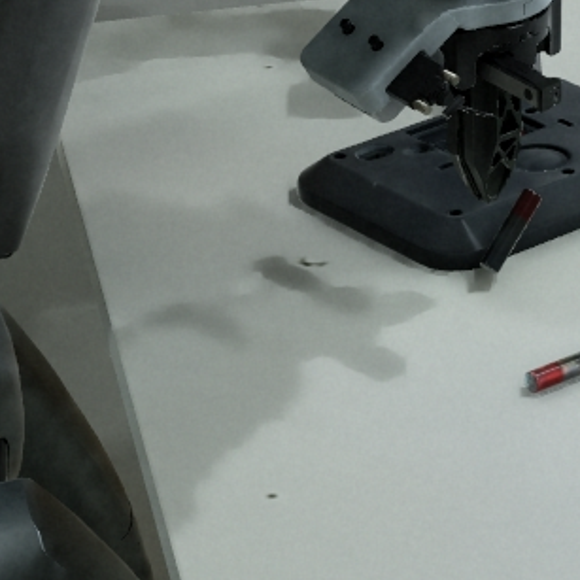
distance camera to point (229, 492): 1.15 meters
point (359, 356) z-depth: 1.26 meters
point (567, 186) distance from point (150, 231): 0.21 meters
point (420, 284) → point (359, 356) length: 0.08 meters
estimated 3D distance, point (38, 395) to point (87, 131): 0.15 meters
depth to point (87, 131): 1.50 meters
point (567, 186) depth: 1.37 meters
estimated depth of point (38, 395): 1.49 meters
